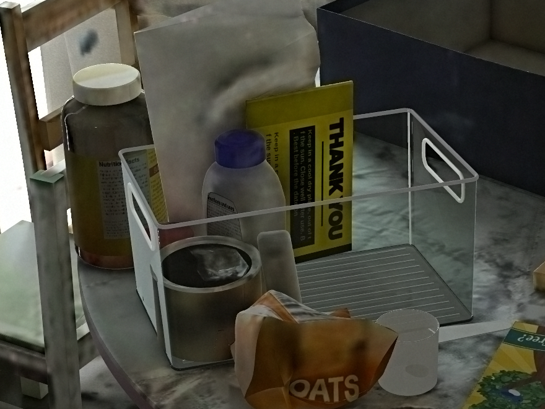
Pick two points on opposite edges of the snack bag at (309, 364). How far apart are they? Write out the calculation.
Actual span ≈ 11.1 cm
Opposite edges: (230, 344), (377, 381)
Apparent span = √((377 - 230)² + (381 - 344)²) = 152 px
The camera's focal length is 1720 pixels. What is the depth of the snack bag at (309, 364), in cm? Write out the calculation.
Distance from the camera = focal length · actual span / apparent span = 1720 · 11.1 / 152 = 125.6 cm
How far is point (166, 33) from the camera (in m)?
1.30
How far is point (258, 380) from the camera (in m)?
1.17
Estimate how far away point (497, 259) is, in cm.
141.5
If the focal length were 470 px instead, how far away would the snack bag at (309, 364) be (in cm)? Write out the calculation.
Distance from the camera = focal length · actual span / apparent span = 470 · 11.1 / 152 = 34.3 cm
